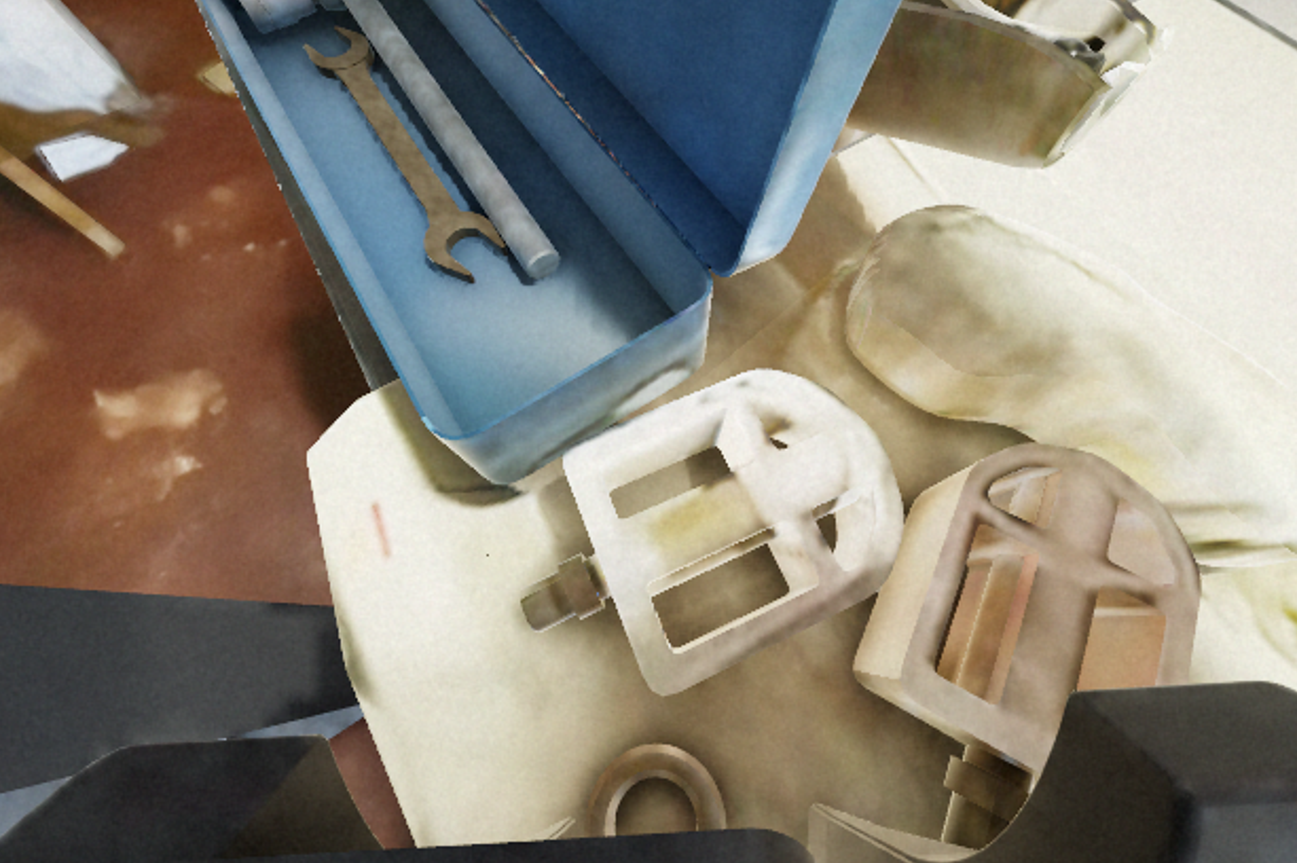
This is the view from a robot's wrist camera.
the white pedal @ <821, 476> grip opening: 6.5 centimetres
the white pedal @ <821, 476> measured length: 10.4 centimetres
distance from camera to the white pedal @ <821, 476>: 14.0 centimetres
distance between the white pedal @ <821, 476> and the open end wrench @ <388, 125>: 22.8 centimetres
